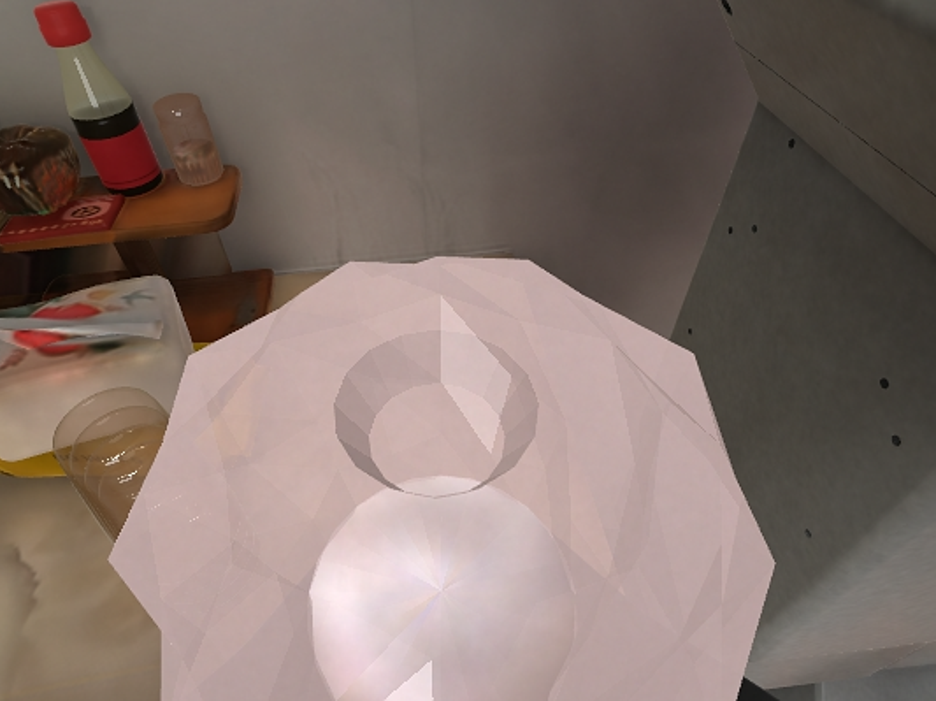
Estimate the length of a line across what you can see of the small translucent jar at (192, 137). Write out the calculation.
Real span ≈ 4.0 cm
Edge pixels: (166, 146), (211, 131)
Span in pixels = √((211 - 166)² + (146 - 131)²) = 47 px
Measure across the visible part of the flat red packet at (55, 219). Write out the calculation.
Real span ≈ 9.6 cm
Edge pixels: (3, 227), (119, 211)
Span in pixels = √((119 - 3)² + (227 - 211)²) = 117 px
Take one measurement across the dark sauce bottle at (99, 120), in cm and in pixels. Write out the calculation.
Real span ≈ 5.0 cm
Edge pixels: (77, 131), (133, 105)
Span in pixels = √((133 - 77)² + (131 - 105)²) = 62 px
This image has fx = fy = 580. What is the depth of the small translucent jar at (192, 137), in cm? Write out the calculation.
Distance from the camera = focal length · real span / span in pixels = 580 · 4.0 / 47 = 49.4 cm
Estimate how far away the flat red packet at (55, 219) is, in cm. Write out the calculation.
Distance from the camera = focal length · real span / span in pixels = 580 · 9.6 / 117 = 47.6 cm
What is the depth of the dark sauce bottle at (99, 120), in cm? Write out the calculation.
Distance from the camera = focal length · real span / span in pixels = 580 · 5.0 / 62 = 46.8 cm
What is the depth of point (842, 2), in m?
0.149
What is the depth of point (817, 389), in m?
0.255
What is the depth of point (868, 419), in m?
0.228
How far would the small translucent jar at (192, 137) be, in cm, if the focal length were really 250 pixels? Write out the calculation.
Distance from the camera = focal length · real span / span in pixels = 250 · 4.0 / 47 = 21.3 cm
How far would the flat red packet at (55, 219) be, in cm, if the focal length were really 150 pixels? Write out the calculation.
Distance from the camera = focal length · real span / span in pixels = 150 · 9.6 / 117 = 12.3 cm
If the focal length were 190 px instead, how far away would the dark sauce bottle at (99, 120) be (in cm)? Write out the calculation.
Distance from the camera = focal length · real span / span in pixels = 190 · 5.0 / 62 = 15.3 cm
